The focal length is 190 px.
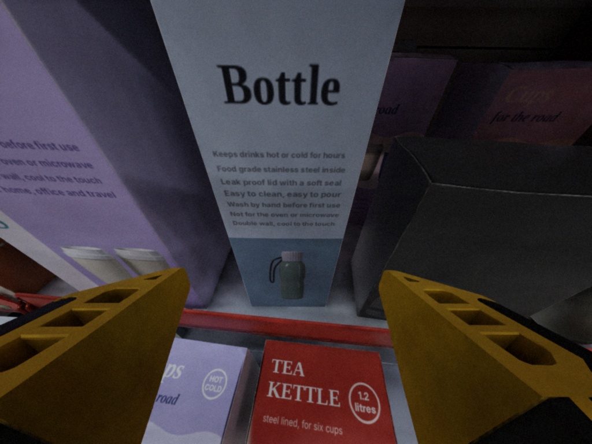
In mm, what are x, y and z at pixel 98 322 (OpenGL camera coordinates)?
(-53, -27, -51)

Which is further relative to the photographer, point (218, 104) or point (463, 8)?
point (463, 8)

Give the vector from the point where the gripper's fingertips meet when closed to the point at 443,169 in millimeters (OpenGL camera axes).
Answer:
(90, 57, -15)

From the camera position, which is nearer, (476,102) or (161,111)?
(161,111)

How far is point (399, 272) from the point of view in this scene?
0.296ft

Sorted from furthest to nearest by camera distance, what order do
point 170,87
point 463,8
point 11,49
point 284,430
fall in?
point 463,8
point 284,430
point 170,87
point 11,49

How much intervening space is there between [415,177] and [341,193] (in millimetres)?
47

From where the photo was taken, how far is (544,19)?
389mm

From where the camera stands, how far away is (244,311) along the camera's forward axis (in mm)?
222

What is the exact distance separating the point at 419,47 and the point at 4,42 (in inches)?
24.46

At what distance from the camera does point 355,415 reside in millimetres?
223

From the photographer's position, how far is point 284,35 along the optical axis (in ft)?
0.233

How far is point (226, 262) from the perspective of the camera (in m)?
0.272

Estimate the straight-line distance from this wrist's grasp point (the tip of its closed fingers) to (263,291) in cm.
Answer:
11.8

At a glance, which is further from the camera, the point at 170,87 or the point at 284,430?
the point at 284,430

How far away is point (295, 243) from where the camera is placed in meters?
0.149

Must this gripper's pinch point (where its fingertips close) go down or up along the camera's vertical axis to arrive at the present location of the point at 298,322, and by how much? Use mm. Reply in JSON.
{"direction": "down", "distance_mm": 76}

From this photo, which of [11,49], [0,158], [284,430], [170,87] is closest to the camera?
[11,49]

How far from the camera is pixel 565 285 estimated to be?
14.1 cm

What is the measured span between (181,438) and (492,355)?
0.287m

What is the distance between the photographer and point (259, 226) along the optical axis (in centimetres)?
13.7

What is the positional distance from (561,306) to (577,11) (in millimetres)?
609

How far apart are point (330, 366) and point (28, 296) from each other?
0.367 m

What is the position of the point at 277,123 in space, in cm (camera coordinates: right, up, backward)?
(-0.9, 4.7, -9.1)

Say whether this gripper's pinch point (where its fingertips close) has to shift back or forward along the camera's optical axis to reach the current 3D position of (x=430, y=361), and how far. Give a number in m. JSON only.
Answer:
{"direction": "back", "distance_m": 0.034}

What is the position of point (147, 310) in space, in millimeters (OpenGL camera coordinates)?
(-52, -31, -67)

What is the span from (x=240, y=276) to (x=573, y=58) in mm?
775
